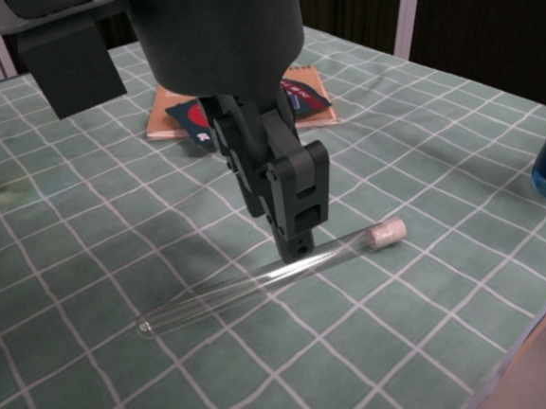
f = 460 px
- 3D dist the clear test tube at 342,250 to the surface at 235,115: 15.9cm
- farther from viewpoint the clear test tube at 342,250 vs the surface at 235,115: the clear test tube at 342,250
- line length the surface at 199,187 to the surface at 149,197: 4.8cm
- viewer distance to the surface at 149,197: 43.3cm
